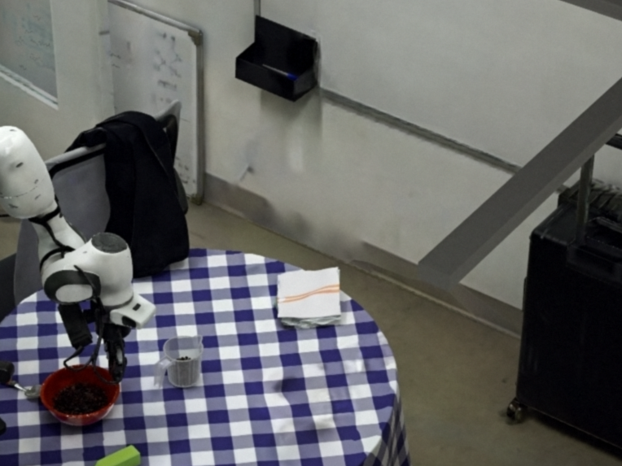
Out of the black suitcase at pixel (616, 305) and the red bowl at pixel (47, 393), the one further from the camera is the black suitcase.
The z-distance from the camera to the white towel at pixel (313, 288) is 4.3 meters.
The distance between the lens and the clear plastic cup at pixel (178, 350) is 4.1 meters.
The spot at pixel (122, 406) has a depth from the camera of 4.0 meters.
